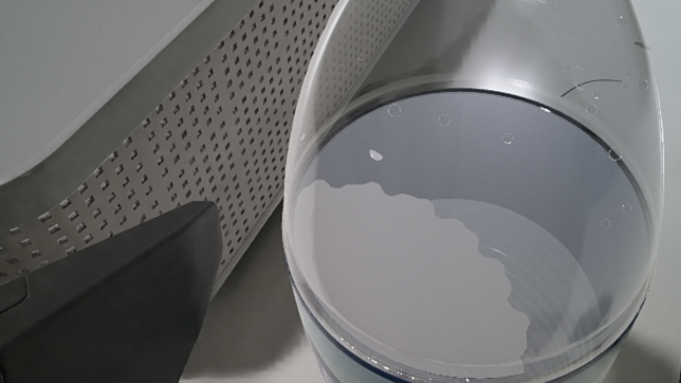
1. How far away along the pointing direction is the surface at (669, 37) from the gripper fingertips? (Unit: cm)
26.6 centimeters
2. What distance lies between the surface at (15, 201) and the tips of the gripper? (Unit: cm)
10.2 centimeters
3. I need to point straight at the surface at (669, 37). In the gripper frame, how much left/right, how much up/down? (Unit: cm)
13.7 centimeters right and 2.2 centimeters down
